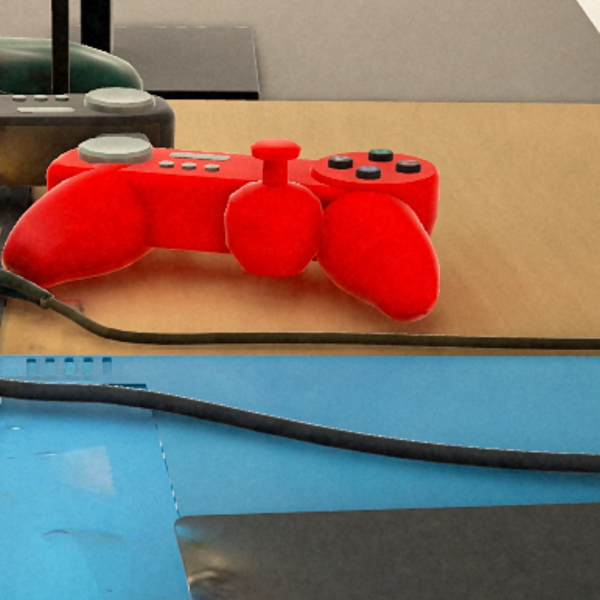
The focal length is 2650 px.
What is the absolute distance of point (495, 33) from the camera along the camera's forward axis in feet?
6.160

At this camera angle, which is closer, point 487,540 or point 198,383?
point 487,540

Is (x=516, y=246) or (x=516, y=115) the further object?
(x=516, y=115)

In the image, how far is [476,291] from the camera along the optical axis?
1018 mm

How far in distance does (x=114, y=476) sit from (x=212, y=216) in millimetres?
204

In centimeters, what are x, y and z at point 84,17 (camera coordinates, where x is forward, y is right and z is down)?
(168.7, -13.7, -18.0)

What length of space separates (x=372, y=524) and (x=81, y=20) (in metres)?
0.956

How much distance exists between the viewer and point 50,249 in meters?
0.992

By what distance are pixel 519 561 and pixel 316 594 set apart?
0.208 ft

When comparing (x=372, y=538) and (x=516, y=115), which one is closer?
(x=372, y=538)

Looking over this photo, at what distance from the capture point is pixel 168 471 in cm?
82.3

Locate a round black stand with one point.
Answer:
(59,36)

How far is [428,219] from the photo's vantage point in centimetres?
100.5

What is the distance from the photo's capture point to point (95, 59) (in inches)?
57.11

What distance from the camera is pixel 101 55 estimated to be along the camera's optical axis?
1.474 m

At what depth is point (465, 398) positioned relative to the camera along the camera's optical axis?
35.11 inches

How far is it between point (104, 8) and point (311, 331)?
2.480 feet

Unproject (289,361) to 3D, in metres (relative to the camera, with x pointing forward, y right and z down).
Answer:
(0.924, -0.004, 0.021)
